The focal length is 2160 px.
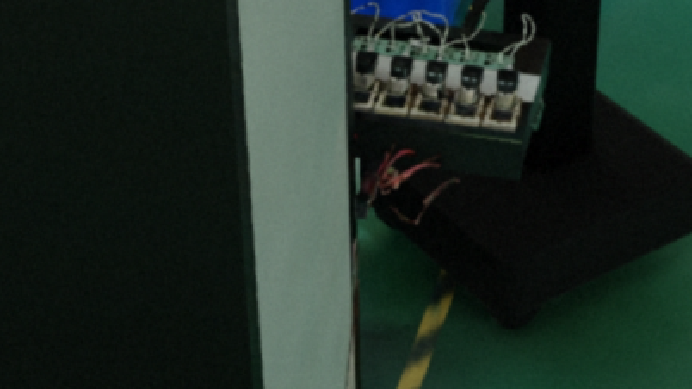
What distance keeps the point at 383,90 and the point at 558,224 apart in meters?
0.689

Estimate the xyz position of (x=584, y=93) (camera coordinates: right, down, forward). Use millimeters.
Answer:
(529, -223, 4798)

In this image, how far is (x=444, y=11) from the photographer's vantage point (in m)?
5.710

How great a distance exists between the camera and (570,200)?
4.773m

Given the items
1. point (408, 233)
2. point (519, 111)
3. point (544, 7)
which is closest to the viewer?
point (519, 111)

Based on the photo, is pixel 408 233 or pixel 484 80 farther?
pixel 408 233

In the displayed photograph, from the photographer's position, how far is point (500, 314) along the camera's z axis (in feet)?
15.444

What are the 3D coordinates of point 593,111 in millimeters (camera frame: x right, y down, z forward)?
(554, -187, 4847)

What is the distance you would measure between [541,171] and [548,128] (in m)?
0.115

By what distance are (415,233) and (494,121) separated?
80.5 centimetres

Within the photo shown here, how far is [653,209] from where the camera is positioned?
4.795 metres

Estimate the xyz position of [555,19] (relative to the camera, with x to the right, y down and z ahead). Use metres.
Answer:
(0.446, -0.373, 4.616)

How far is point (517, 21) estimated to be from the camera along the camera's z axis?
4.688 metres

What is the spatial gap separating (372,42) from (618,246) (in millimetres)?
875

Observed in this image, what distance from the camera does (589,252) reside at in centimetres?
473.8

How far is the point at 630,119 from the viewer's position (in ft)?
16.442

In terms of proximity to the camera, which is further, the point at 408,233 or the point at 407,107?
the point at 408,233

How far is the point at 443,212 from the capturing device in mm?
4763

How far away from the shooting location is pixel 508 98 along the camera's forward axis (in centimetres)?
414.4

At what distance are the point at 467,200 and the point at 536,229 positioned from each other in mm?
180

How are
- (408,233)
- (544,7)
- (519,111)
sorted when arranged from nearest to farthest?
(519,111), (544,7), (408,233)

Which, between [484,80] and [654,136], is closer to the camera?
[484,80]

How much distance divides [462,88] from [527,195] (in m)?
0.685
